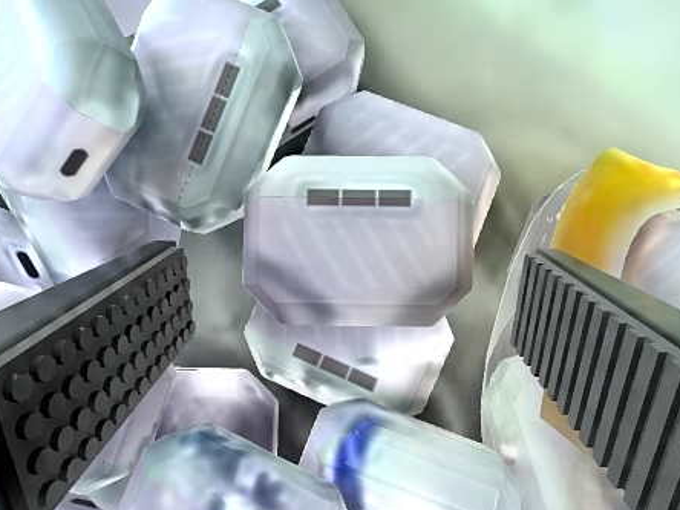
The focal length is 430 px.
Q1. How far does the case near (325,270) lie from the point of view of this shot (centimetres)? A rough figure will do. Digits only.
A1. 10

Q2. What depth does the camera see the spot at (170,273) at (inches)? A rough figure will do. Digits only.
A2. 3

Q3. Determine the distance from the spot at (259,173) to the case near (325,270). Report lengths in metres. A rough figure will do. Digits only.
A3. 0.03

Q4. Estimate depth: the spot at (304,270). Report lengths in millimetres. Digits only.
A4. 103

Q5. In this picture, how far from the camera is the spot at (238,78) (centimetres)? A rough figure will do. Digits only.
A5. 11

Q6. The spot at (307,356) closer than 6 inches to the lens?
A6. Yep

